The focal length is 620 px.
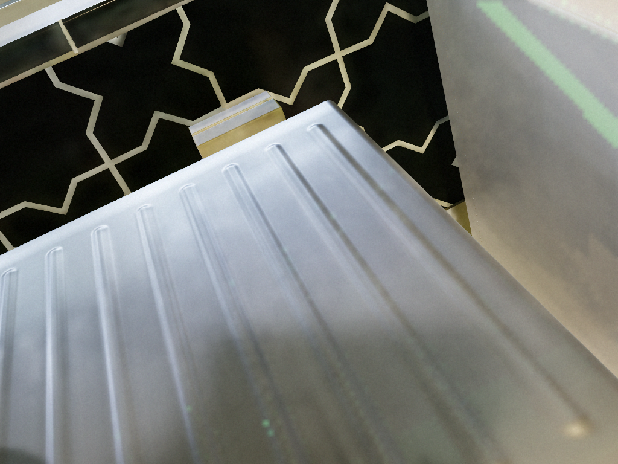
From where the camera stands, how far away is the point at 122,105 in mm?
497

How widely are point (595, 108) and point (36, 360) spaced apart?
0.295 meters

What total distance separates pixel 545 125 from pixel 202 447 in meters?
0.258

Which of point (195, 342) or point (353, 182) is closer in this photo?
point (195, 342)

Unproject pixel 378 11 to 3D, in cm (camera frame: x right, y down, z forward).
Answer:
(5.9, -18.7, 52.8)

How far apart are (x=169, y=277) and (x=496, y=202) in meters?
0.283

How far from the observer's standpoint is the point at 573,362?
0.685 ft

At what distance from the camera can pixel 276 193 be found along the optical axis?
340mm

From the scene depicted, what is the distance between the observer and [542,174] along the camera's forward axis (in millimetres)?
386

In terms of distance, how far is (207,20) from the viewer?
1.588 ft

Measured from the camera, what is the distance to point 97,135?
1.648 feet

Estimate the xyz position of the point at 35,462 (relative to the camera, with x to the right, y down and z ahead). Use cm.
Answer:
(-11.0, 9.2, 24.9)

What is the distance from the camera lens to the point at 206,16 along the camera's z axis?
1.582 feet

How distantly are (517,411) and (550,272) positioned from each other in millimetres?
263

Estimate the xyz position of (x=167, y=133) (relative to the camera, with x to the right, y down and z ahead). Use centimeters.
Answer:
(-11.9, -8.3, 52.1)

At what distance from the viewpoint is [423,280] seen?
258mm

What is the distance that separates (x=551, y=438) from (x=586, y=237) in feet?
0.669

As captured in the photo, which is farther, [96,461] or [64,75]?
[64,75]

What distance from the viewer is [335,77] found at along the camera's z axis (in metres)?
0.546

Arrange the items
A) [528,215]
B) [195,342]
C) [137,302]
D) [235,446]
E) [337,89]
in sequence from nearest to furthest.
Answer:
1. [235,446]
2. [195,342]
3. [137,302]
4. [528,215]
5. [337,89]

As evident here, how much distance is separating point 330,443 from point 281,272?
93 millimetres

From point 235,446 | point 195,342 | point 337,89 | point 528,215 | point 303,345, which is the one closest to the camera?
point 235,446

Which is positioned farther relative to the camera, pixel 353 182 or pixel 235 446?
pixel 353 182
